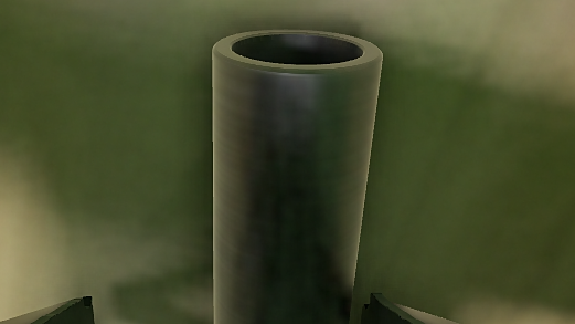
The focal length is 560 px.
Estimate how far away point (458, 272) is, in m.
0.146
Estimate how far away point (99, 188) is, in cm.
13.8
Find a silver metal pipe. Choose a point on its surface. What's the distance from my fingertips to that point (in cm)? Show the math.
Where the fingertips would meet: pixel (228, 318), depth ≈ 14.5 cm
Silver metal pipe: pixel (262, 264), depth ≈ 10.9 cm
Forward = object depth - fingertip depth = 10.9 - 14.5 = -3.6 cm
Right of the fingertips ≈ 0.7 cm
Down from the fingertips ≈ -2.0 cm
Straight-line distance = √(forward² + right² + down²) = √((-3.6)² + 0.7² + (-2.0)²) = 4.2 cm
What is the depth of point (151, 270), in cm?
14.9
